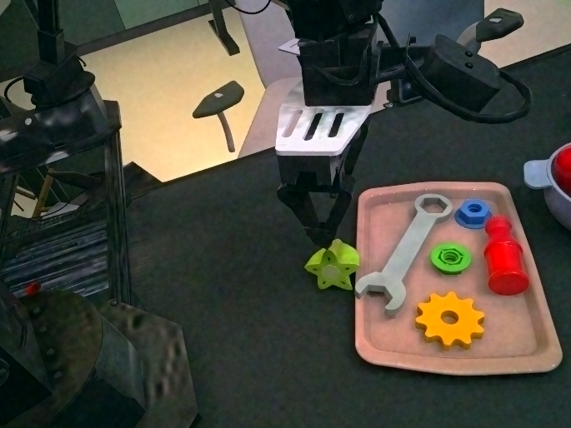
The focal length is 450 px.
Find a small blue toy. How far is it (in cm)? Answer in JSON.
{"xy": [475, 220], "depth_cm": 44.1}
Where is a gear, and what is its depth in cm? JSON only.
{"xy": [432, 312], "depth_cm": 37.8}
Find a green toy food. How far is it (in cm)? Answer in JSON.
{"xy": [323, 266], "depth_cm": 41.7}
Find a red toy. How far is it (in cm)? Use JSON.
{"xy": [506, 261], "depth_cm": 37.6}
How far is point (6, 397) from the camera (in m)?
0.265
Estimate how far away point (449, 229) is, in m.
0.449
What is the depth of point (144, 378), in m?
0.365
